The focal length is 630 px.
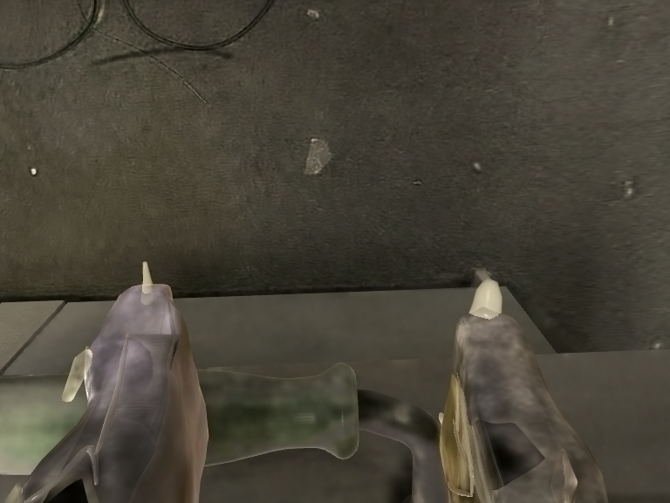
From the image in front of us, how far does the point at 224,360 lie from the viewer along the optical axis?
0.699 m

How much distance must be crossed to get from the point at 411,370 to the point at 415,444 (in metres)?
0.068

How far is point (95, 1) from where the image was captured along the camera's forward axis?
813 millimetres

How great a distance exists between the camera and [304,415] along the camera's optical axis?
0.393 feet

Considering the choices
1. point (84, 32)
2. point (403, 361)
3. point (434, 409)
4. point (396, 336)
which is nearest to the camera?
point (434, 409)

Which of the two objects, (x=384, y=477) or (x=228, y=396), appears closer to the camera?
(x=228, y=396)

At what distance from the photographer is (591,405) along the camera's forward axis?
0.173 m

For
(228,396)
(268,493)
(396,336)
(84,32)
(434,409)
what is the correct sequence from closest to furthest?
(228,396)
(268,493)
(434,409)
(396,336)
(84,32)

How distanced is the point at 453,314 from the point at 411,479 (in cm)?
66.2

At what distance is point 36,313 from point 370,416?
31.82 inches

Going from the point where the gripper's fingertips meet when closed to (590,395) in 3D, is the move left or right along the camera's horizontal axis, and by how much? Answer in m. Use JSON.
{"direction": "right", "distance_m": 0.073}

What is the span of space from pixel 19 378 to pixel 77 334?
698 millimetres

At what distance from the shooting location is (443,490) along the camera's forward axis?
13.0 centimetres

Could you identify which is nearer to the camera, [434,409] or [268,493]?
[268,493]

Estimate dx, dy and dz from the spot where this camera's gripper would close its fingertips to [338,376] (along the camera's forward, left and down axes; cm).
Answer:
(3.6, -0.2, 0.9)

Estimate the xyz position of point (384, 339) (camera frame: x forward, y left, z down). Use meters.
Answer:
(0.737, -0.057, 0.102)

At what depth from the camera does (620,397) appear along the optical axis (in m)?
0.177

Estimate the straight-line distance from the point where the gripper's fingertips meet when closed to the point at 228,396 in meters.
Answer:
0.041

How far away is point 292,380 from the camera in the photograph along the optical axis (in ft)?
0.412

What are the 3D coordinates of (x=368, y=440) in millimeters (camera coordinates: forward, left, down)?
(161, -9, 48)

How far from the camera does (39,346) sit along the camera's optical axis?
0.742 m

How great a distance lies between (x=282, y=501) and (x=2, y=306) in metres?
0.829

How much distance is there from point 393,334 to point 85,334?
0.373 meters

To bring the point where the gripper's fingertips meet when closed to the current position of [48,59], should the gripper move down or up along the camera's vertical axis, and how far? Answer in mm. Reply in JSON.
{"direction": "up", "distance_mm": 278}

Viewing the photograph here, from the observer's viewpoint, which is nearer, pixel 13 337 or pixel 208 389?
pixel 208 389

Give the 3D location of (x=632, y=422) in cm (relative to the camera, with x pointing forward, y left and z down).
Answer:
(16.6, -7.8, 4.5)

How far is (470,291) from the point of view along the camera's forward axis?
86.5 cm
